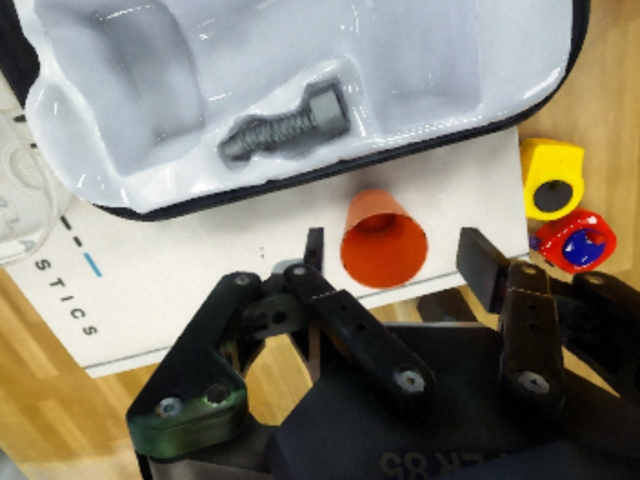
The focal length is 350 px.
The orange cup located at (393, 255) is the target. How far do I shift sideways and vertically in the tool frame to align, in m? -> right 0.006 and down 0.014
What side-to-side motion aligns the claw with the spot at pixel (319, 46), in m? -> left 0.034
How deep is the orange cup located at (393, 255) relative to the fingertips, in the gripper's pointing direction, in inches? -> 0.5
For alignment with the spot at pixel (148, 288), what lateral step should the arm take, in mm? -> left 150
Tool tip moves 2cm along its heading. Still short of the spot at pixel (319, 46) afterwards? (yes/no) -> no
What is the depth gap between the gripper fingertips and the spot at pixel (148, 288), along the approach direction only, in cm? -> 4.0
